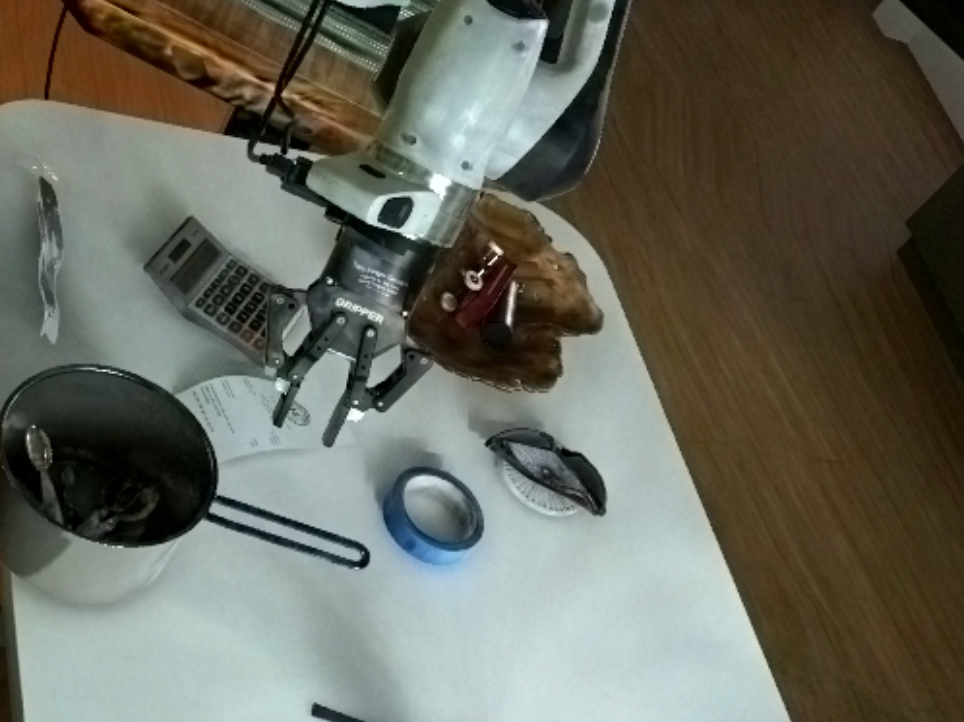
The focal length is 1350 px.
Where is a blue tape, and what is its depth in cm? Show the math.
Pixel: (428, 554)
Edge pixels: (396, 480), (468, 551)
Span in pixels = sqrt((468 - 396)**2 + (551 - 480)**2) = 101 px
Physical span ~ 9.4 cm
Depth = focal length * physical span / span in pixels = 1350 * 9.4 / 101 = 125.6 cm
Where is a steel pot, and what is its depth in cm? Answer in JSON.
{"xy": [95, 444], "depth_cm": 114.2}
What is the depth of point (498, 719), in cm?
118.3
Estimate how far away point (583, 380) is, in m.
1.494
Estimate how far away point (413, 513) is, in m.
1.276
